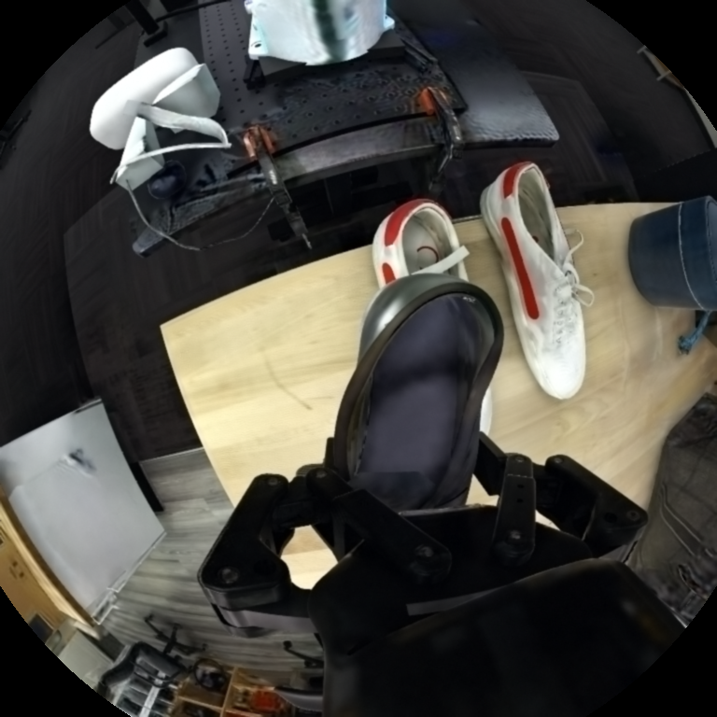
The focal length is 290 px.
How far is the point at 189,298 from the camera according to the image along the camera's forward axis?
1105 millimetres

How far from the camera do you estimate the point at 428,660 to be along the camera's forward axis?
2.3 cm

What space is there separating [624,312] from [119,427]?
1.936 meters

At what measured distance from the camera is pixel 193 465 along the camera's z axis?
3.981 feet

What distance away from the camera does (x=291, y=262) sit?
3.586 feet

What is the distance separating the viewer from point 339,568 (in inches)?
2.47

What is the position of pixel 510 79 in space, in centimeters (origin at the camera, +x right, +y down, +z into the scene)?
(22.3, -41.0, 24.7)

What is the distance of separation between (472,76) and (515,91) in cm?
6.8

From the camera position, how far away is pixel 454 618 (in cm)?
2.8

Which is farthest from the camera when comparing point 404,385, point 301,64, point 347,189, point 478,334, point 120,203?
point 120,203

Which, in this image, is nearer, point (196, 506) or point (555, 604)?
point (555, 604)

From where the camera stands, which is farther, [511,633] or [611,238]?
[611,238]

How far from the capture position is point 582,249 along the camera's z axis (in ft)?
0.866

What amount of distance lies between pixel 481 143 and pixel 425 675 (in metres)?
0.421

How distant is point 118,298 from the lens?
1095 mm

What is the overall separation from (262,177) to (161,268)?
45.27 inches

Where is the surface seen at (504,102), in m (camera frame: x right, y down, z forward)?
(0.200, -0.351, 0.255)
